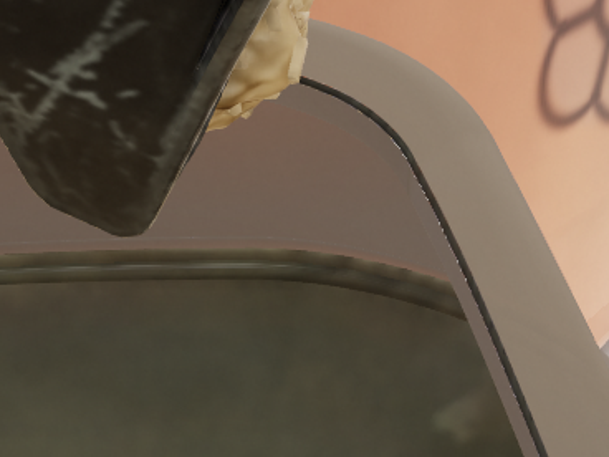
Q1. whats closer to the camera point (234, 88) or point (81, 333)
A1. point (234, 88)

Q2. distance between point (495, 70) and point (480, 419)? Answer in millimeters. Leave out the unit.
A2. 60

Q3. Distance from point (424, 356) to point (67, 366)? Answer in millimeters. Leave out the unit.
A3. 52

Q4. What's the range from the camera to point (348, 333)? Answer in millimeters. Leave out the unit.
A4. 503

Q5. Determine the distance from point (81, 333) to point (234, 88). Answer in millimeters. Leave out the unit.
A5. 150

Q6. Tell me the distance between the camera and point (67, 366). Answer in millimeters. Leave out the unit.
A6. 507

Q7. How far does the camera sit from point (424, 356)? Answer in millimeters. Leave out the unit.
A7. 498

